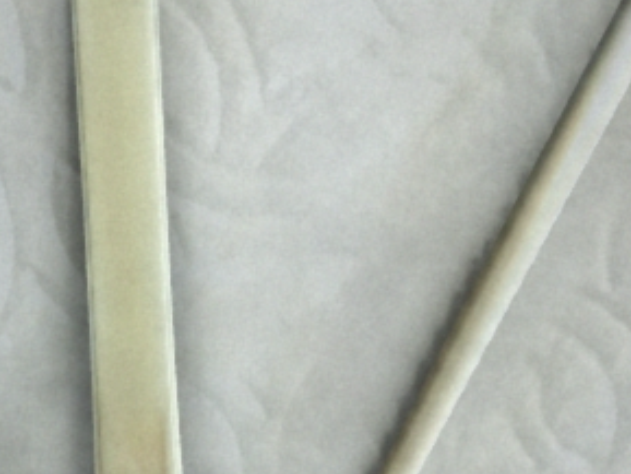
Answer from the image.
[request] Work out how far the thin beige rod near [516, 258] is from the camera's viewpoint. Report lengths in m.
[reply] 0.136 meters
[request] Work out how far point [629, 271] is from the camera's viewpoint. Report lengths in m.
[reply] 0.144 meters
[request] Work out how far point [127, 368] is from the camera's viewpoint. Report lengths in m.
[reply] 0.130 meters
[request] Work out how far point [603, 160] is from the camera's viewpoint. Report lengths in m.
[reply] 0.134 meters
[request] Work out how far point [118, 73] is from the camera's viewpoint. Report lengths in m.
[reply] 0.116 meters
